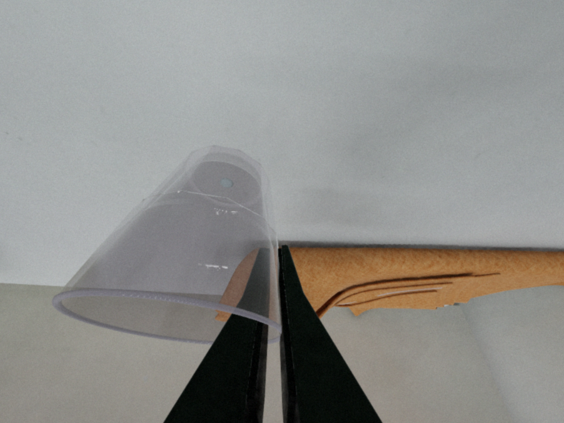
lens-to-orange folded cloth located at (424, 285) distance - 29.1 cm
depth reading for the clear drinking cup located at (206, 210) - 7.9 cm
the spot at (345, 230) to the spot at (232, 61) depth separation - 13.7 cm
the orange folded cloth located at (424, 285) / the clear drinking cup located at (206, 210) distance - 31.8 cm
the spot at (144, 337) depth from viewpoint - 42.1 cm
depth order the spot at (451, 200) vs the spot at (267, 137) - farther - The spot at (451, 200)
